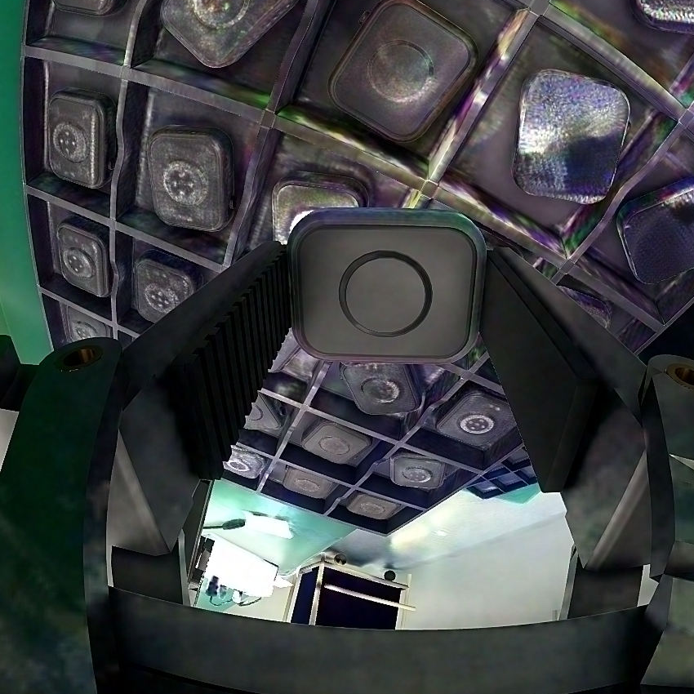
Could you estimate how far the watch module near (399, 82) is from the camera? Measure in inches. About 4.9 in
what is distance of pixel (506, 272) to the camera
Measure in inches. About 3.4 in
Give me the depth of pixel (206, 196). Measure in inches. About 6.7 in
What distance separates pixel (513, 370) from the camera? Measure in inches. About 3.0 in
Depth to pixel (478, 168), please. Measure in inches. About 6.0 in
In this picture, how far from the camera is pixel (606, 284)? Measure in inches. About 6.1 in
